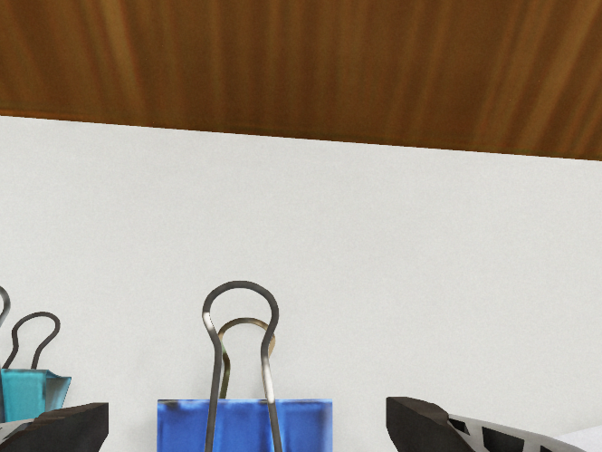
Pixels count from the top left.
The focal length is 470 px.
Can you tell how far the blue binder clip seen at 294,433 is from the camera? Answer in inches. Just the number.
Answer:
5.4
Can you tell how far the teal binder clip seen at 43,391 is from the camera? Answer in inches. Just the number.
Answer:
5.6
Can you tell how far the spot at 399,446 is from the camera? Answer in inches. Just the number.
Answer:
4.3
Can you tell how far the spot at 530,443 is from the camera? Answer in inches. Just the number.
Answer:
3.1
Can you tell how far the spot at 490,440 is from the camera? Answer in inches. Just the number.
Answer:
3.5
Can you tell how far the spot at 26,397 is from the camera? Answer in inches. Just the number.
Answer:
5.6
